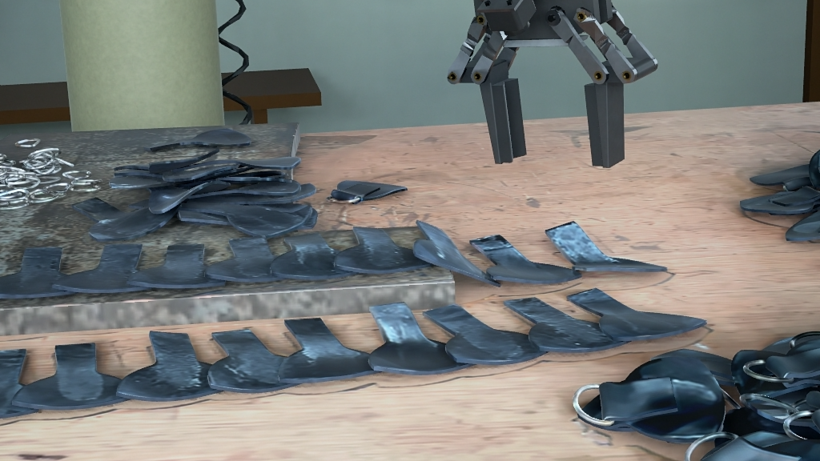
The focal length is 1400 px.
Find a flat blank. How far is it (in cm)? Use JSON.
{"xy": [110, 270], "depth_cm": 75.3}
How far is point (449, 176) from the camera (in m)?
1.01
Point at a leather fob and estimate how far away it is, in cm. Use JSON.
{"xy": [369, 191], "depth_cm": 95.8}
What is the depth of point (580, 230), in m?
0.82
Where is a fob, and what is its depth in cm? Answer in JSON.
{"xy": [689, 397], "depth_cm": 57.0}
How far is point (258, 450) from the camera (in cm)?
56.8
